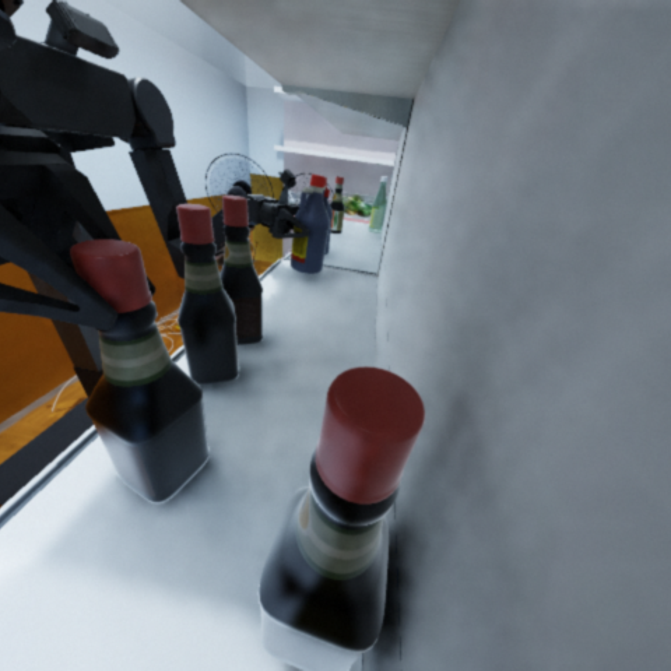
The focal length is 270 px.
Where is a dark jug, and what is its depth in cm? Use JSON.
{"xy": [311, 215], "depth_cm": 62.8}
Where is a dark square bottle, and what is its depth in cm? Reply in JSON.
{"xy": [147, 413], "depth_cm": 18.5}
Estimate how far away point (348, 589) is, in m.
0.114
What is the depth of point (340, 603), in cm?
11.4
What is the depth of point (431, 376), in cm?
13.9
